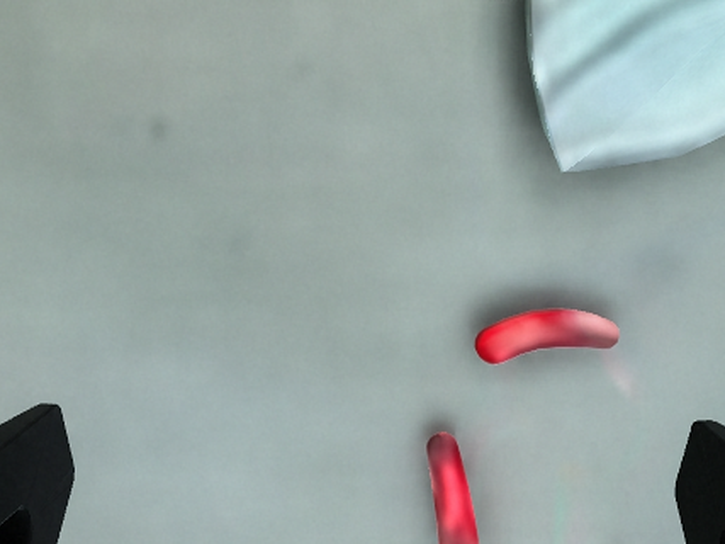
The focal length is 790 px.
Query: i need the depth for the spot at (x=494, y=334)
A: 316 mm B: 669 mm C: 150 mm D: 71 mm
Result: C
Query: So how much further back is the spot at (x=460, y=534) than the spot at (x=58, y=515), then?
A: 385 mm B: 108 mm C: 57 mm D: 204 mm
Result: C
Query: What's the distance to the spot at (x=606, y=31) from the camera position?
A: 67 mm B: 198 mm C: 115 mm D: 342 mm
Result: C
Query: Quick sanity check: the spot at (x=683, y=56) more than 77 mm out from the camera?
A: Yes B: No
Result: A
